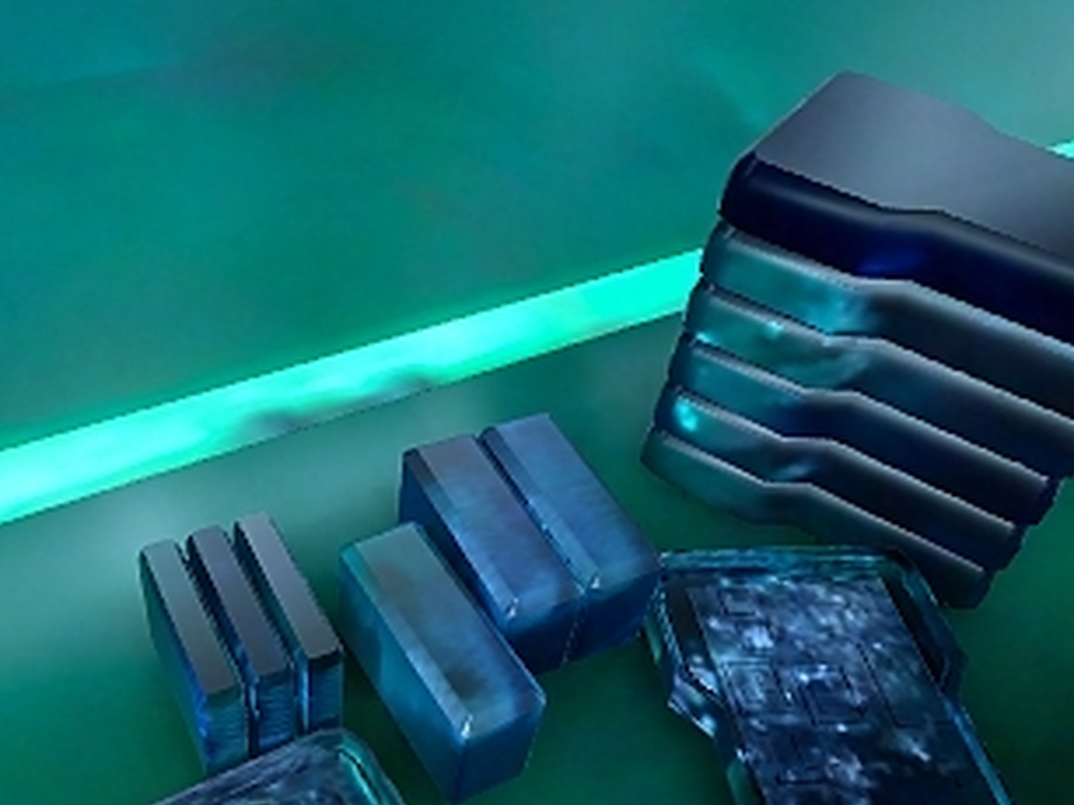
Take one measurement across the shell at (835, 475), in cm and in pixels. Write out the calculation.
Physical size ≈ 14.2 cm
Opposite edges: (654, 404), (1019, 549)
Size in the image = √((1019 − 654)² + (549 − 404)²) = 393 px
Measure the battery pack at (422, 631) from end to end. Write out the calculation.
Physical size ≈ 9.4 cm
Opposite edges: (364, 537), (514, 779)
Size in the image = √((514 − 364)² + (779 − 537)²) = 285 px
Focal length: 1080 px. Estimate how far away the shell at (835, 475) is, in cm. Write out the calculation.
Distance = focal length × physical size / size in the image = 1080 × 14.2 / 393 = 39.0 cm
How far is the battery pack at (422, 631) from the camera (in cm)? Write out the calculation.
Distance = focal length × physical size / size in the image = 1080 × 9.4 / 285 = 35.6 cm
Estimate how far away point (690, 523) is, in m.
0.448
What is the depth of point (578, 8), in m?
0.792
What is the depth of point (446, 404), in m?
0.490
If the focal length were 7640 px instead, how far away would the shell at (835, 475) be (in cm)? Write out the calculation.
Distance = focal length × physical size / size in the image = 7640 × 14.2 / 393 = 276.1 cm
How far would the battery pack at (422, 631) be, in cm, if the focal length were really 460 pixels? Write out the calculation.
Distance = focal length × physical size / size in the image = 460 × 9.4 / 285 = 15.2 cm
